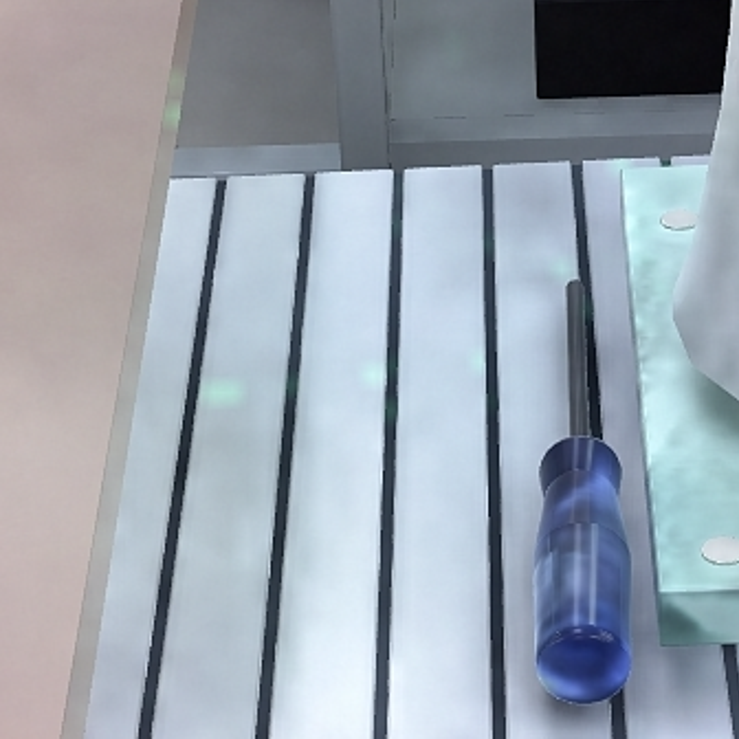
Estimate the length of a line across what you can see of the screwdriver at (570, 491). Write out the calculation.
Actual size ≈ 2.1 cm
Edges: (541, 491), (620, 491)
Size in the image = 620 - 541 = 79 px
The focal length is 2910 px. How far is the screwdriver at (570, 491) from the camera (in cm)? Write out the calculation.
Depth = focal length × actual size / size in the image = 2910 × 2.1 / 79 = 77.4 cm
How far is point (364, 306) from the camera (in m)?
0.907
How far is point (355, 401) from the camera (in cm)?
86.1
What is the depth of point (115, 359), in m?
0.598
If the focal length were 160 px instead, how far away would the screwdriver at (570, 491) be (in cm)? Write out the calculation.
Depth = focal length × actual size / size in the image = 160 × 2.1 / 79 = 4.3 cm
